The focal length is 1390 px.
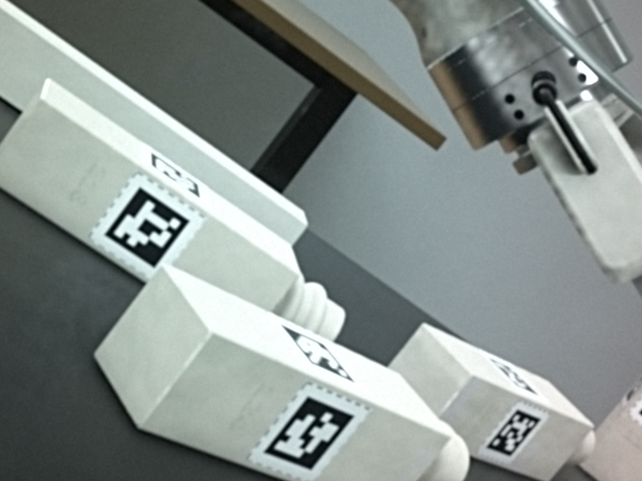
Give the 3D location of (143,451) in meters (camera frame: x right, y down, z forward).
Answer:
(-0.042, 0.050, 0.331)

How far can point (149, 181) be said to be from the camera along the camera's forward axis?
435 mm

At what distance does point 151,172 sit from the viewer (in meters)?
0.435

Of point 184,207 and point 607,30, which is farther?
point 607,30

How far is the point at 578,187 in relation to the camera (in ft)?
1.893

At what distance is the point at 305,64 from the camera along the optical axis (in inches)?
99.94

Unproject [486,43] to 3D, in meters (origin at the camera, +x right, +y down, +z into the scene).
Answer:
(0.075, -0.090, 0.630)

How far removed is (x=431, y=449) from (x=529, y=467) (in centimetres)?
17.6

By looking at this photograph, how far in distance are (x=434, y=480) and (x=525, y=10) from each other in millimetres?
281

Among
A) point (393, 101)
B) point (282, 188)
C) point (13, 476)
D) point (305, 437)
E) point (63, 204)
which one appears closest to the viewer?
point (13, 476)

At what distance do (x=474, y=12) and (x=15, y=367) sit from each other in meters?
0.363

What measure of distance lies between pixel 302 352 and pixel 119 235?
0.318 ft

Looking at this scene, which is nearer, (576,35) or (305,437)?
(305,437)

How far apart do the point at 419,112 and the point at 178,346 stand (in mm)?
2033

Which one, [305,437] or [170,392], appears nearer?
[170,392]

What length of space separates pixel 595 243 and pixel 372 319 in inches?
4.43

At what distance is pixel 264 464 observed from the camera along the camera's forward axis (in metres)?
0.367

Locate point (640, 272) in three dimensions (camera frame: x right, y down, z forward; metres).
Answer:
(0.133, 0.014, 0.579)

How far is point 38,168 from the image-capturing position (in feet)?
1.410

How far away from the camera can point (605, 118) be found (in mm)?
578

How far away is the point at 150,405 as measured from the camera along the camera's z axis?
338mm

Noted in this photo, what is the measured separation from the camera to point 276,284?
0.452 m

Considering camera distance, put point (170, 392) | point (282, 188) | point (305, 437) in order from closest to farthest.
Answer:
1. point (170, 392)
2. point (305, 437)
3. point (282, 188)
